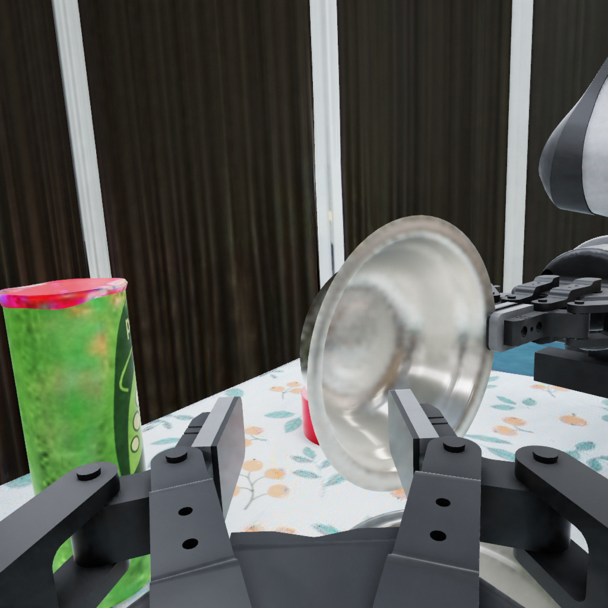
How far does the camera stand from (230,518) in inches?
14.53

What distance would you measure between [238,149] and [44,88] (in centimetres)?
34.7

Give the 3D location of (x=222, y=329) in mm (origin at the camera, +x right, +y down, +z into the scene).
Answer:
(-177, 55, 1020)

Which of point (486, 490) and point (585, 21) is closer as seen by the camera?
point (486, 490)

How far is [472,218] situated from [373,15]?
0.51m

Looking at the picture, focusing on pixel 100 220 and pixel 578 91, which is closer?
pixel 100 220

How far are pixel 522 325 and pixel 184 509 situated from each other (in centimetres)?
22.5

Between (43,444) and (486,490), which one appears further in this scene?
(43,444)

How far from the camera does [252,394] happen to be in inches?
24.58

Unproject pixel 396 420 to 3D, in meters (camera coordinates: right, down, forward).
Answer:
(0.027, 0.034, 0.139)

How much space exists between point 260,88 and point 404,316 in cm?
78.1

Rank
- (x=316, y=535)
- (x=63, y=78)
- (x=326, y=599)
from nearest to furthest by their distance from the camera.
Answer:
1. (x=326, y=599)
2. (x=316, y=535)
3. (x=63, y=78)

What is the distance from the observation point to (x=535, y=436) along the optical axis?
1.577ft

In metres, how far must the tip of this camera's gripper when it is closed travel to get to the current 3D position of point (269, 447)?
0.35

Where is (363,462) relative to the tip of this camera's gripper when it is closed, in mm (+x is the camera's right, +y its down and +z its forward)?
(24, 35, 68)

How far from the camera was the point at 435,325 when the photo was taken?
277mm

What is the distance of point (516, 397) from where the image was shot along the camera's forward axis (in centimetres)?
57.9

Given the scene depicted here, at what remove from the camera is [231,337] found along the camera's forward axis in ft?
3.36

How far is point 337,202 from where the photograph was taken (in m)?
0.94

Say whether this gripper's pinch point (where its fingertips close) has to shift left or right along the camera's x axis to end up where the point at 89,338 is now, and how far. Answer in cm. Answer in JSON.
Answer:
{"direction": "left", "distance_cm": 12.3}

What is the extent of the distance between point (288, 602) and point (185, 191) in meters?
0.96

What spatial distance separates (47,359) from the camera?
0.26m

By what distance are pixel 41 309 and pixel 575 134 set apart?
44.3 cm

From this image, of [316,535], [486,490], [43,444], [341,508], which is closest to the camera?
[486,490]

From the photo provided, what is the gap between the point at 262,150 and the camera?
37.02 inches

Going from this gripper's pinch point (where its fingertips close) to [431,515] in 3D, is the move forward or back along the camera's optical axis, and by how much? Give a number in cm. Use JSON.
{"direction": "back", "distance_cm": 7.4}

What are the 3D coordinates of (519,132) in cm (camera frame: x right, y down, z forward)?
(53.6, -42.6, 117.2)
